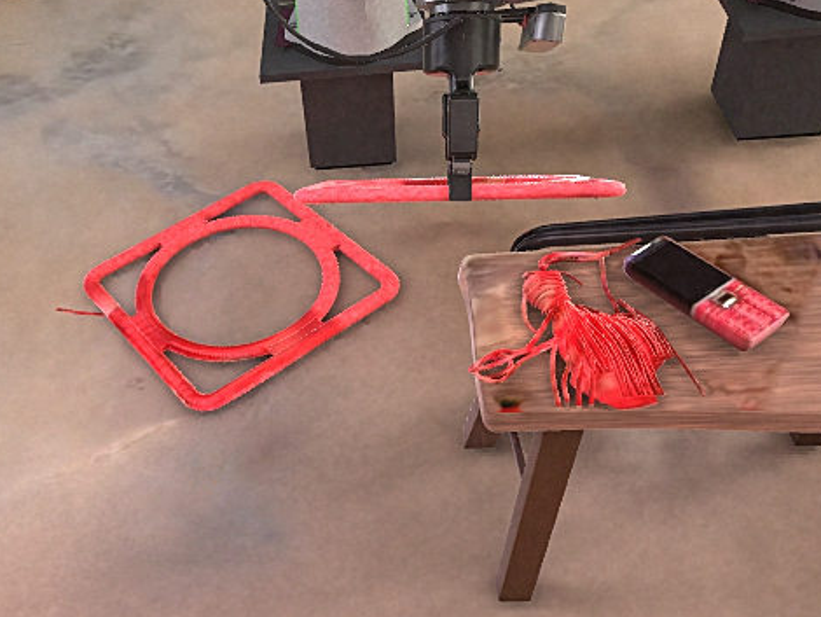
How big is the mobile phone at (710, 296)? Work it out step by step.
Physical size ≈ 12.1 cm
Edge pixels: (638, 250), (770, 334)
Size in the image = sqrt((770 - 638)^2 + (334 - 250)^2) = 156 px
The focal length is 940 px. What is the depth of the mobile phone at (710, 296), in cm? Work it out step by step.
Distance = focal length * physical size / size in the image = 940 * 12.1 / 156 = 72.9 cm
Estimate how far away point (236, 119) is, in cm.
155.3
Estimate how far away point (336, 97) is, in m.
1.33
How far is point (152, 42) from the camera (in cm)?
176.3
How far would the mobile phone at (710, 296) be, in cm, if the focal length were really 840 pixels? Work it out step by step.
Distance = focal length * physical size / size in the image = 840 * 12.1 / 156 = 65.2 cm
